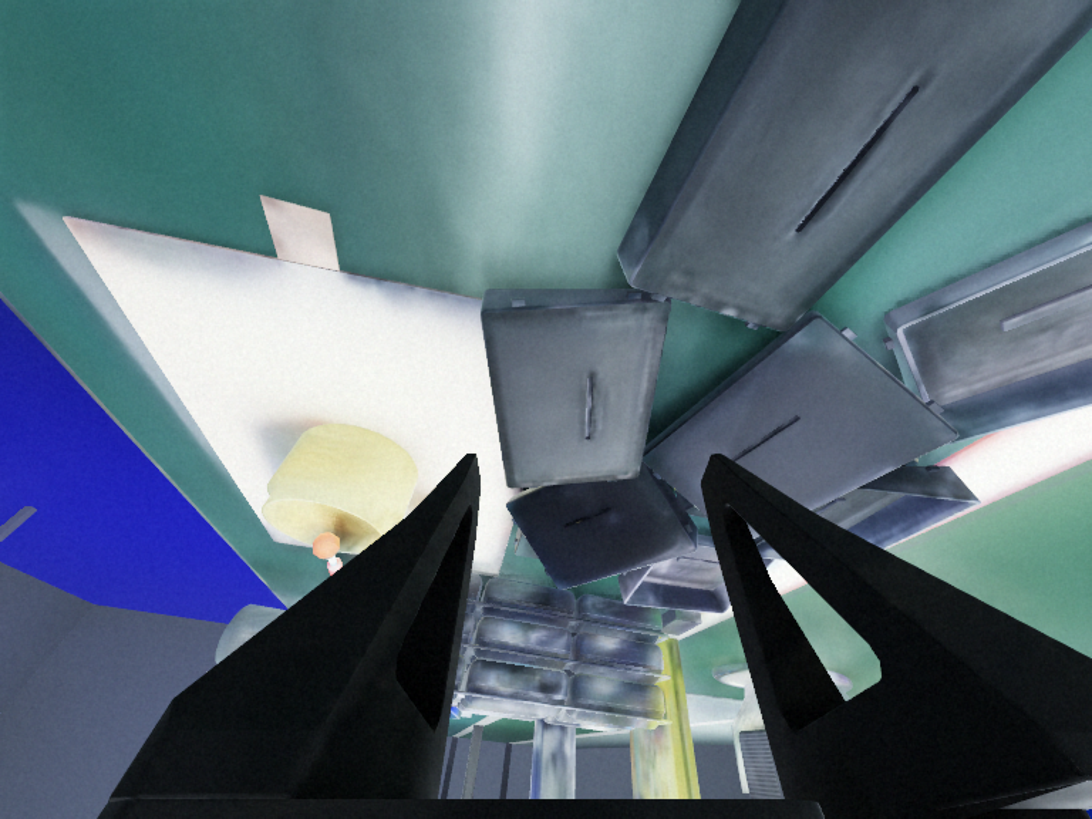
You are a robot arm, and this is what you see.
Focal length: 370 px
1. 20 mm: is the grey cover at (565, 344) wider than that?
yes
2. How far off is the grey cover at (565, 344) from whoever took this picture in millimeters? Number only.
113
